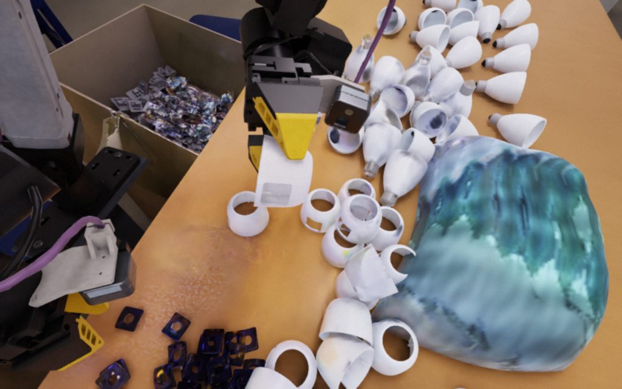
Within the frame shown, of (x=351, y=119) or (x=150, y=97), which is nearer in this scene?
(x=351, y=119)

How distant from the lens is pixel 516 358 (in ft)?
1.163

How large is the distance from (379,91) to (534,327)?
0.508 meters

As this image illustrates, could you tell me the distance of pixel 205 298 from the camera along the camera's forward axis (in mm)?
407

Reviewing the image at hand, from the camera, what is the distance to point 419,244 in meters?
0.429

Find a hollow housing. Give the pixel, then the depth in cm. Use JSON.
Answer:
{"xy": [277, 169], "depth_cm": 24.0}

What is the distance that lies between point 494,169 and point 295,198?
0.331 metres

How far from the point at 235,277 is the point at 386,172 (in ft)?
0.997

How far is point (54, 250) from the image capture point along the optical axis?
0.641 feet

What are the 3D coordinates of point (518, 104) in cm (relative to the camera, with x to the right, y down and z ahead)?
(50.6, -22.0, 70.3)

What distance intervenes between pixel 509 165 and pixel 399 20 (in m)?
0.554

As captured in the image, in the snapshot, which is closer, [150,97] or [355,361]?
[355,361]

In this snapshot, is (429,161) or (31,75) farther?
(429,161)

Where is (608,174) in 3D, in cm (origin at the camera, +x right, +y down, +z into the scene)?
(61.9, -4.1, 60.0)

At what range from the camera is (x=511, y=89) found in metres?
0.651

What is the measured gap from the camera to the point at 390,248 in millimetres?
422

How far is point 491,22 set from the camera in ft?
2.692

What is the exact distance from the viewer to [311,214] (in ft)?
1.476
